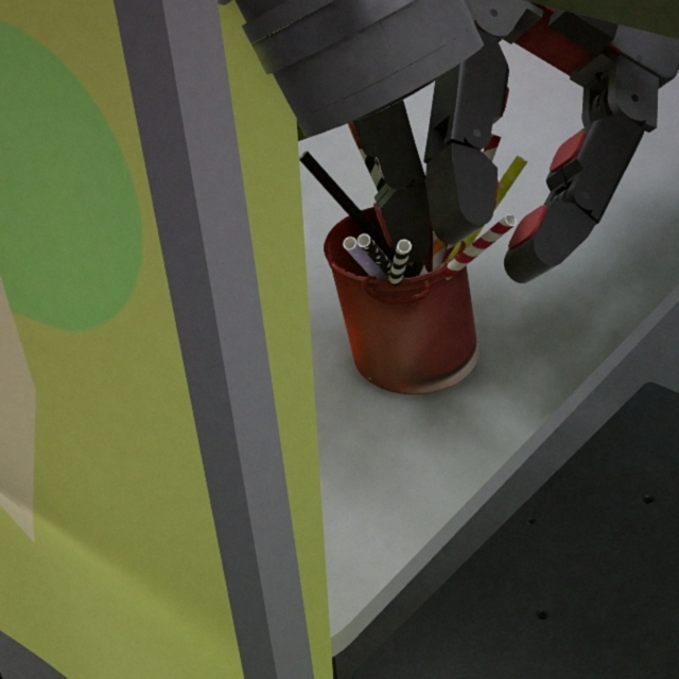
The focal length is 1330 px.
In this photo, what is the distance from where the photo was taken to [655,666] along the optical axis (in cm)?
117.3

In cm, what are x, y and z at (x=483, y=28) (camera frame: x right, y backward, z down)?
(9.8, -90.3, -21.1)

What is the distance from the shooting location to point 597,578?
1259mm

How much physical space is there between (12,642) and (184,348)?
146.7 cm

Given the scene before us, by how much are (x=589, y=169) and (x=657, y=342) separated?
1341 mm

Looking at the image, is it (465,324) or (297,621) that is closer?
(297,621)

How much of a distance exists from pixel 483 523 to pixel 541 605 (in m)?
0.660

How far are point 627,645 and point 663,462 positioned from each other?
24.7cm

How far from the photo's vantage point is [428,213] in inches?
36.68

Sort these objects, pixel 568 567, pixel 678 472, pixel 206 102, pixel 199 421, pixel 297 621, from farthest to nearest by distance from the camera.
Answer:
pixel 678 472 > pixel 568 567 > pixel 297 621 > pixel 199 421 > pixel 206 102

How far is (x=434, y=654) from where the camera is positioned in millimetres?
1205

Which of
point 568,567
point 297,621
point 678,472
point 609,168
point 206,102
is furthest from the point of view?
point 678,472

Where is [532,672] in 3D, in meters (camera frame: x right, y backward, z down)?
(0.171, -1.180, 0.295)

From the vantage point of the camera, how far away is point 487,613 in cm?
123.7

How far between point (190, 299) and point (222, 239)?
0.084ft

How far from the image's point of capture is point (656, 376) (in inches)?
83.72

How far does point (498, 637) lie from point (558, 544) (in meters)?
0.130

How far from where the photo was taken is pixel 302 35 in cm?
51.4

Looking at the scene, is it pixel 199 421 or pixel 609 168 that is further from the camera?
pixel 609 168

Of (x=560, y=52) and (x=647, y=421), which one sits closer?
(x=560, y=52)

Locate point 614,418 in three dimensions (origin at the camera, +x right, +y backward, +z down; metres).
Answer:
(0.297, -1.436, 0.085)

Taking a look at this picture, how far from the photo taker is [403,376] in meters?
0.972

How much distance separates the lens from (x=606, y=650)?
119.2 centimetres
